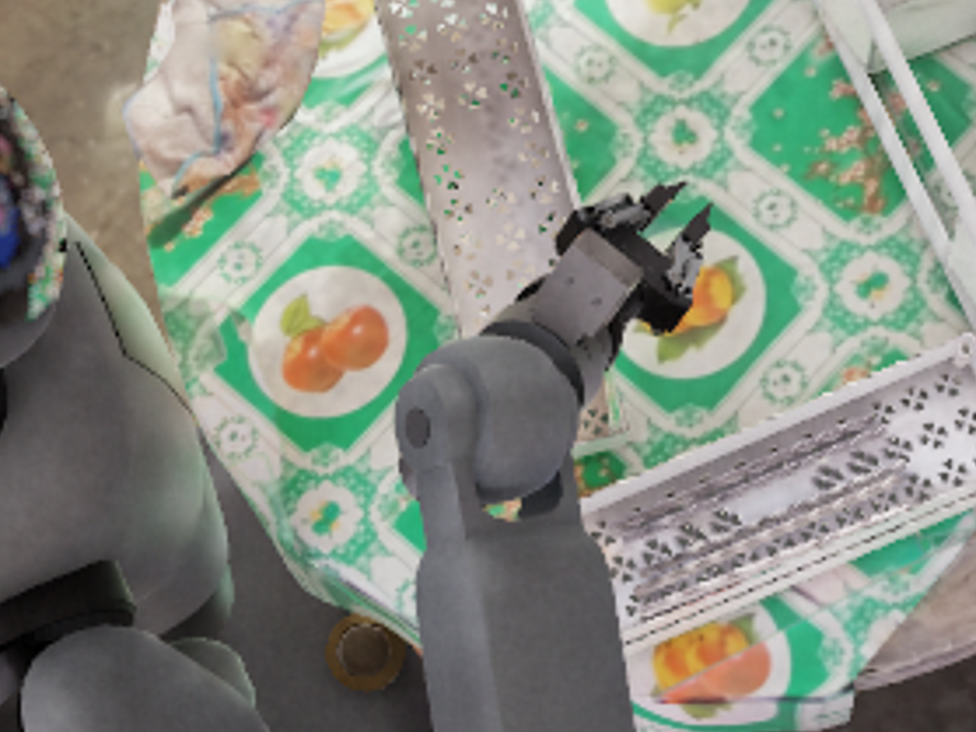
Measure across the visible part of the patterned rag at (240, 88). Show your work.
Physical span ≈ 11.1 cm
Edge pixels: (168, 54), (296, 114)
Span in the image = √((296 - 168)² + (114 - 54)²) = 141 px
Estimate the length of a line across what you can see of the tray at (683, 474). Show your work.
Physical span ≈ 10.3 cm
Edge pixels: (771, 416), (830, 552)
Span in the image = √((830 - 771)² + (552 - 416)²) = 148 px
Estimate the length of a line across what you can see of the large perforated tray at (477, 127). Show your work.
Physical span ≈ 10.0 cm
Edge pixels: (407, 133), (549, 95)
Span in the image = √((549 - 407)² + (133 - 95)²) = 147 px
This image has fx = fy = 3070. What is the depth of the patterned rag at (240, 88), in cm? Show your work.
Depth = focal length · physical span / span in the image = 3070 · 11.1 / 141 = 241.7 cm
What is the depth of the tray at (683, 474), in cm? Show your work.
Depth = focal length · physical span / span in the image = 3070 · 10.3 / 148 = 213.7 cm
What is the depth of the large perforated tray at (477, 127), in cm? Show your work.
Depth = focal length · physical span / span in the image = 3070 · 10.0 / 147 = 208.8 cm
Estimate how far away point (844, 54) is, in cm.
229.0
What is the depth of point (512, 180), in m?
2.068
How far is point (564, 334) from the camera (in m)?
1.753
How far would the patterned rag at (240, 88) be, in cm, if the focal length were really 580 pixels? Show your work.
Depth = focal length · physical span / span in the image = 580 · 11.1 / 141 = 45.7 cm
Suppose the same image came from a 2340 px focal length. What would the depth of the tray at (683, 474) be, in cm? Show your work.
Depth = focal length · physical span / span in the image = 2340 · 10.3 / 148 = 162.9 cm
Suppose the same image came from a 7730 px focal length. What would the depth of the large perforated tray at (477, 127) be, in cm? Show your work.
Depth = focal length · physical span / span in the image = 7730 · 10.0 / 147 = 525.9 cm
